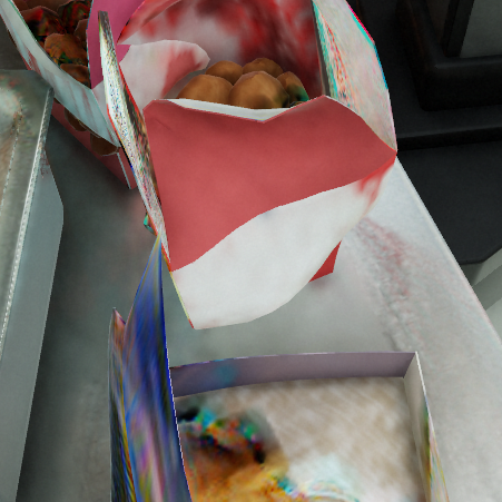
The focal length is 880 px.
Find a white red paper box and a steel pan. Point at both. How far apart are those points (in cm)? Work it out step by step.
White red paper box: at (274, 235), depth ≈ 33.7 cm
Steel pan: at (36, 296), depth ≈ 39.6 cm
Gap in the image plane ≈ 11.0 cm
Depth gap = 39.6 − 33.7 = 5.9 cm
Total distance = √(gap in the image plane² + depth gap²) = √(11.0² + 5.9²) = 12.5 cm
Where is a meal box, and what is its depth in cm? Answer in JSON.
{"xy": [158, 492], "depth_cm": 24.8}
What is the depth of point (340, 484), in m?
0.33
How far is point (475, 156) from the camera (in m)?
1.10
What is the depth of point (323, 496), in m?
0.33
